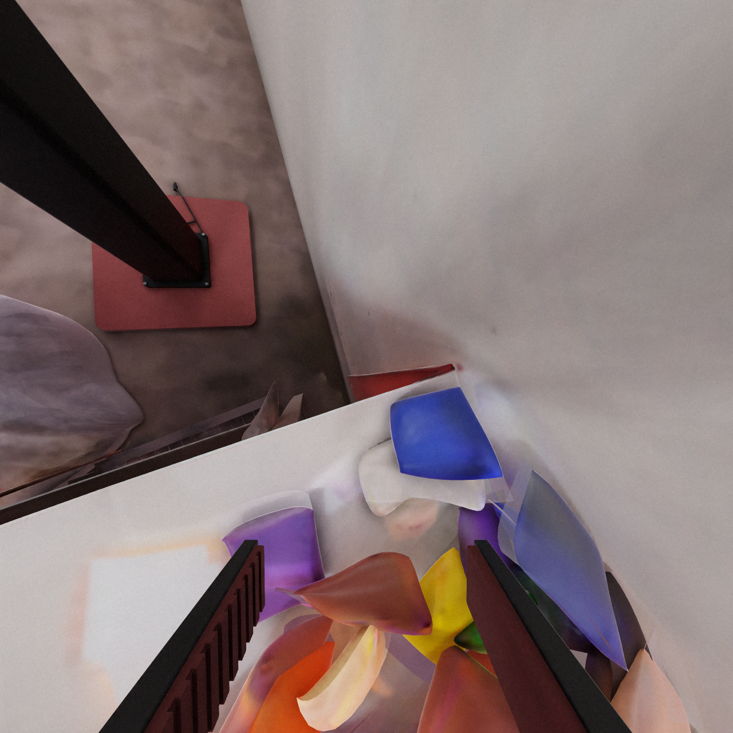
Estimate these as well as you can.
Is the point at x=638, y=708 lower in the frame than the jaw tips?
Yes.
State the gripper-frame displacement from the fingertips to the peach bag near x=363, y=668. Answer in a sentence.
1 mm to the left, 72 mm down and 20 mm forward to get there.
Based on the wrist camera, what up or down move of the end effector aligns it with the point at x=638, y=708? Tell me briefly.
Looks like 75 mm down.
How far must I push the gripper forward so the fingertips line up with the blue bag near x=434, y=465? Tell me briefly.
About 41 mm along the axis.
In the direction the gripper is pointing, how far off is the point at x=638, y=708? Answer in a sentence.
I'd say 9 mm.
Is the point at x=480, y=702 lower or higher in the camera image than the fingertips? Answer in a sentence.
In the camera image, the point at x=480, y=702 appears lower than the fingertips.
